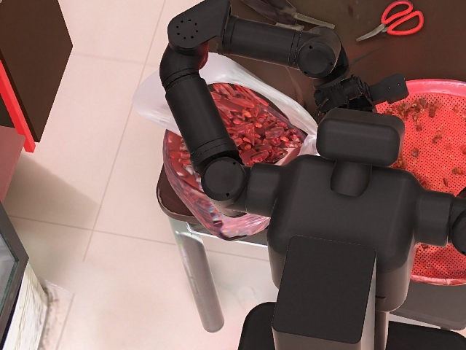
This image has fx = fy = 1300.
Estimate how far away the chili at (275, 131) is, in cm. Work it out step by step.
True size ≈ 4.1 cm
Edge pixels: (265, 134), (283, 130)
Apparent size = √((283 - 265)² + (134 - 130)²) = 18 px
Distance = focal length · true size / apparent size = 1300 · 4.1 / 18 = 296.1 cm
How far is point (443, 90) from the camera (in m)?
2.981
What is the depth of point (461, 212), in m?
2.324
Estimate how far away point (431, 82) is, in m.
2.954
